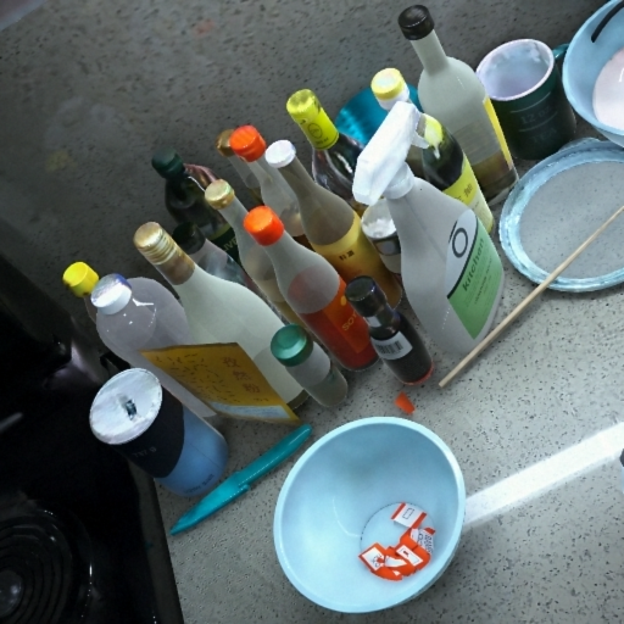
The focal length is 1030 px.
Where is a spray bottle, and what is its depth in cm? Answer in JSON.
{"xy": [433, 252], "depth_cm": 96.1}
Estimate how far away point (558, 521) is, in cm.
93.0
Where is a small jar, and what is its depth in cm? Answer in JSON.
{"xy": [332, 388], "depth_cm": 107.2}
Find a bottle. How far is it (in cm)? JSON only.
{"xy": [290, 263], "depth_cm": 96.9}
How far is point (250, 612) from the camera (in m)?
1.016
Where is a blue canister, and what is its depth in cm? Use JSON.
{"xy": [199, 462], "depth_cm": 108.4}
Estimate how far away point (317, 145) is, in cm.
100.6
